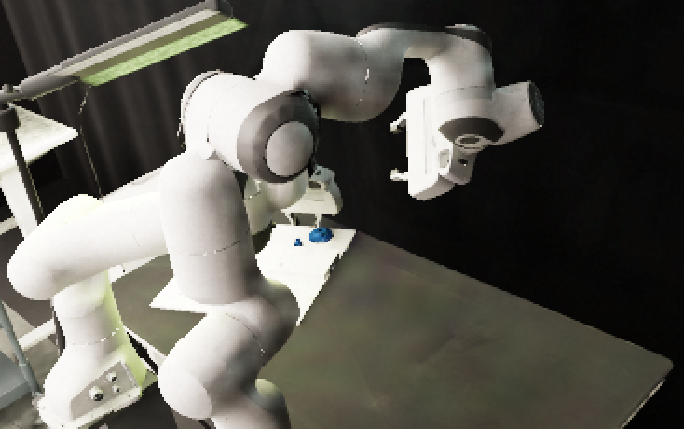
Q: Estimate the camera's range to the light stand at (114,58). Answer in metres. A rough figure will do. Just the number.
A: 1.5
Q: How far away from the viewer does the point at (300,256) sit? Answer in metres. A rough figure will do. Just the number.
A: 1.9
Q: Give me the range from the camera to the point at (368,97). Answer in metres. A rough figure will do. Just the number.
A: 1.0
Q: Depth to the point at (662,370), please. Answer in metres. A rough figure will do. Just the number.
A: 1.4
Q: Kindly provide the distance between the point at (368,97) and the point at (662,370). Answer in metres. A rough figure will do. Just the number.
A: 0.8
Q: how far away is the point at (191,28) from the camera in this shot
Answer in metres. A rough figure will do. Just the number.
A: 1.5
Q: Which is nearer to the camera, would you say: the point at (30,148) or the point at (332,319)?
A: point at (332,319)
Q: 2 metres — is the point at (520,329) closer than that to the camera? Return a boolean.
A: True
